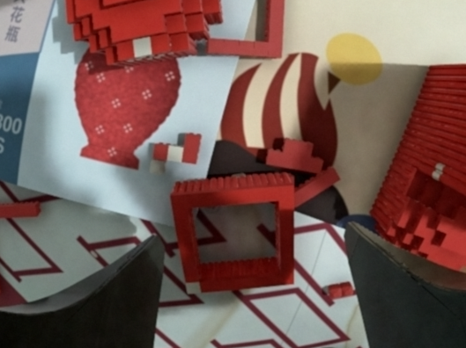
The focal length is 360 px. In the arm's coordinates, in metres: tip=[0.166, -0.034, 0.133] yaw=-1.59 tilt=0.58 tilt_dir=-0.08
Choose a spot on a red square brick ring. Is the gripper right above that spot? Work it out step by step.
Red square brick ring: at (250, 191)
Spot straight below the gripper: (248, 197)
Error right in the picture: about 0.001 m
Error up in the picture: about 0.011 m
Picture right, in the arm's axes = (cos(yaw), sin(yaw)) = (cos(-1.59), sin(-1.59)) = (-0.019, -1.000)
Picture up, in the arm's axes = (-sin(yaw), cos(yaw)) = (1.000, -0.019)
Move = error right * picture right + error up * picture up = 0.001 * (-0.019, -1.000) + 0.011 * (1.000, -0.019) = (0.011, -0.001) m
Goal = tip + move = (0.166, -0.034) + (0.011, -0.001) = (0.177, -0.035) m
Length of the move = sqrt(0.011^2 + (-0.001)^2) = 0.011 m
Lined up (within 0.02 m)? 0.011 < 0.02, so yes
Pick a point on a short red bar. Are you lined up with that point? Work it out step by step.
Short red bar: at (312, 186)
Spot straight below the gripper: (248, 197)
Error right in the picture: about 0.032 m
Error up in the picture: about 0.005 m
Picture right, in the arm's axes = (cos(yaw), sin(yaw)) = (cos(-1.59), sin(-1.59)) = (-0.019, -1.000)
Picture up, in the arm's axes = (-sin(yaw), cos(yaw)) = (1.000, -0.019)
Move = error right * picture right + error up * picture up = 0.032 * (-0.019, -1.000) + 0.005 * (1.000, -0.019) = (0.004, -0.032) m
Goal = tip + move = (0.166, -0.034) + (0.004, -0.032) = (0.170, -0.066) m
Length of the move = sqrt(0.004^2 + (-0.032)^2) = 0.032 m
Lined up (within 0.02 m)? 0.032 >= 0.02, so no
